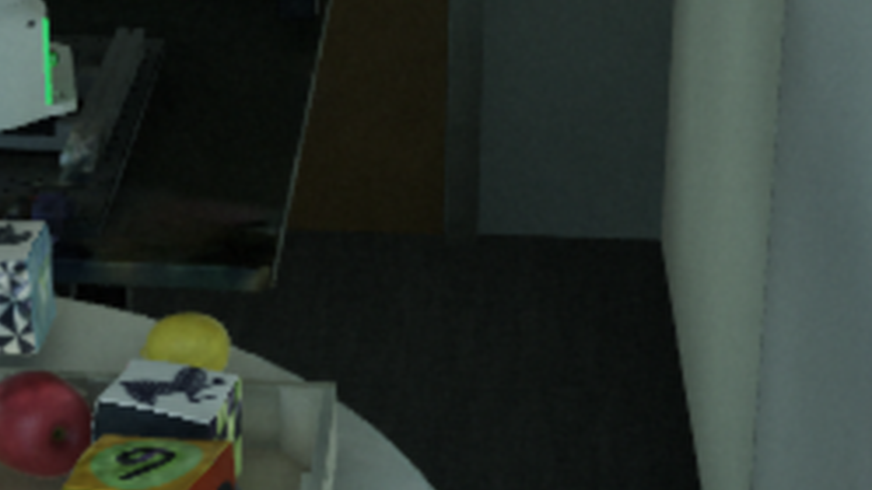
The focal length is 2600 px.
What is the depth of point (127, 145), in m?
2.307
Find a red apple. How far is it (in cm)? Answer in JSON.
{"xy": [54, 442], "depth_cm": 170.6}
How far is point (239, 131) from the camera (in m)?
2.366
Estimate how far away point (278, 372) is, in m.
1.881
